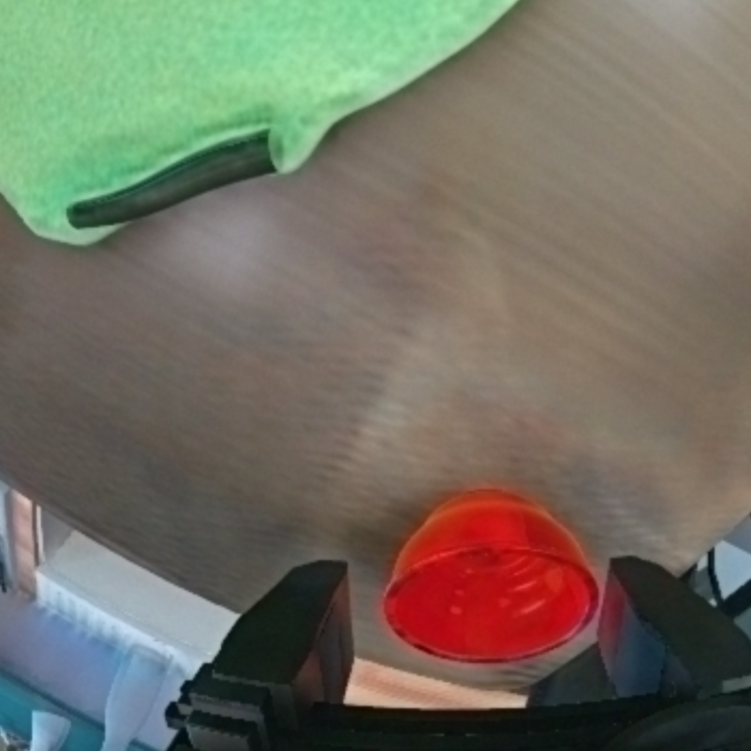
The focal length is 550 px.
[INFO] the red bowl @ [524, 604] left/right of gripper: right
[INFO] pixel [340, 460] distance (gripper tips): 1.8 inches
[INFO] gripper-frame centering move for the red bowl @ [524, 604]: 0.5 inches right / 0.4 inches down
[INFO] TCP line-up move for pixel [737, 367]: 2.4 inches right / 2.0 inches up
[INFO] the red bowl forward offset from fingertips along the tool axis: 0.7 inches
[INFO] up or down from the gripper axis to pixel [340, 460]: up
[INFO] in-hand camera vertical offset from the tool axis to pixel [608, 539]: 0.1 inches up
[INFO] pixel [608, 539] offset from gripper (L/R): 1.5 inches right
